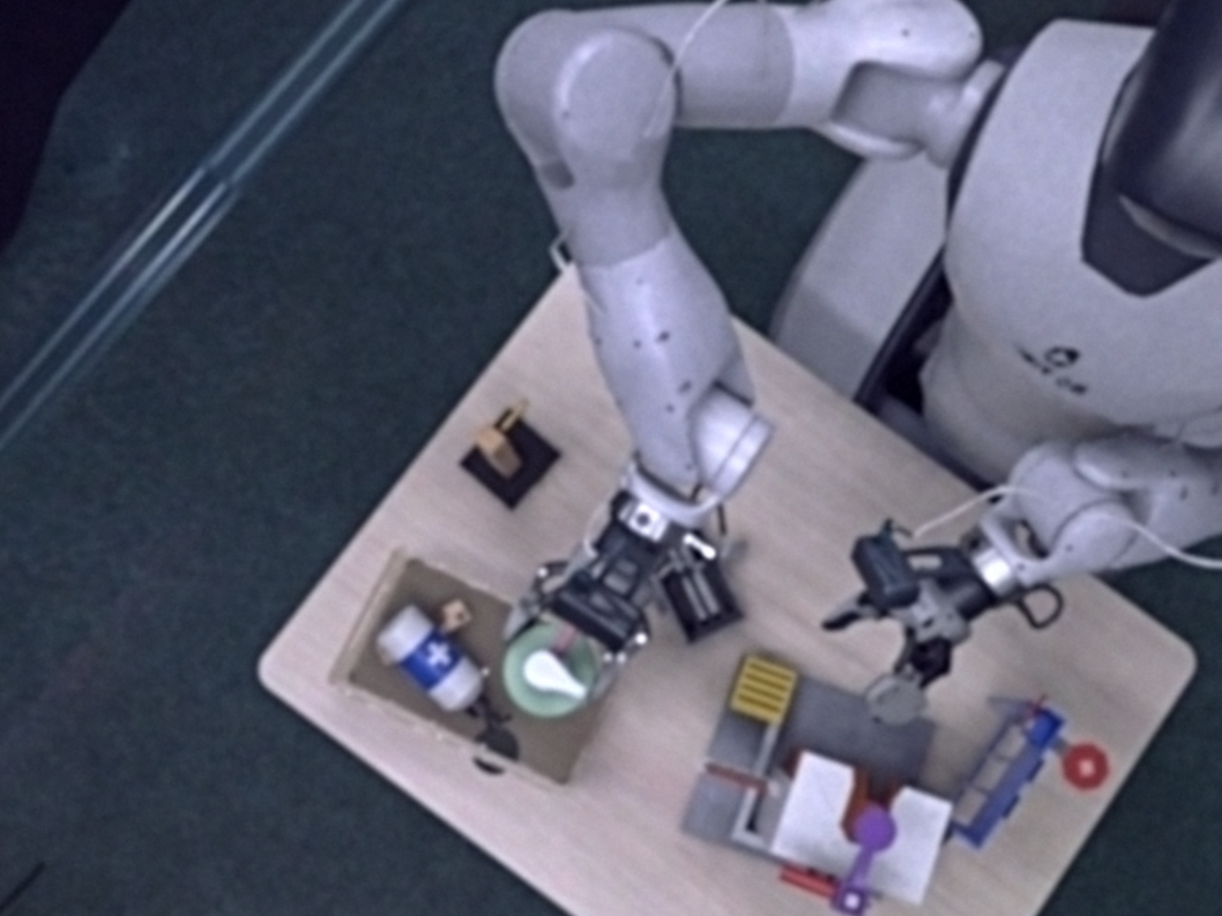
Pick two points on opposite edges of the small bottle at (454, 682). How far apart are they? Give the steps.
Actual span: about 15.3 cm
Opposite edges: (392, 621), (498, 726)
Span in the image = sqrt((498 - 392)^2 + (726 - 621)^2) = 149 px
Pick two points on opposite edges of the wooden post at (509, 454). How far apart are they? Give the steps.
Actual span: about 7.9 cm
Opposite edges: (482, 485), (533, 429)
Span in the image = sqrt((533 - 482)^2 + (485 - 429)^2) = 76 px
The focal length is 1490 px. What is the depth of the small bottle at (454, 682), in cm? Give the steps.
Distance = focal length * actual span / span in the image = 1490 * 15.3 / 149 = 153.0 cm
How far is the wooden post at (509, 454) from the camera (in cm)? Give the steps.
Distance = focal length * actual span / span in the image = 1490 * 7.9 / 76 = 154.9 cm
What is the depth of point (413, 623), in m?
1.468
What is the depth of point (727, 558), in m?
1.548
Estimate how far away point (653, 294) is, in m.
1.126
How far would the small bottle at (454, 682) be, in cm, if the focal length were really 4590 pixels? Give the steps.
Distance = focal length * actual span / span in the image = 4590 * 15.3 / 149 = 471.3 cm
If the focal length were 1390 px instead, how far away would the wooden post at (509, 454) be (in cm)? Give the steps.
Distance = focal length * actual span / span in the image = 1390 * 7.9 / 76 = 144.5 cm
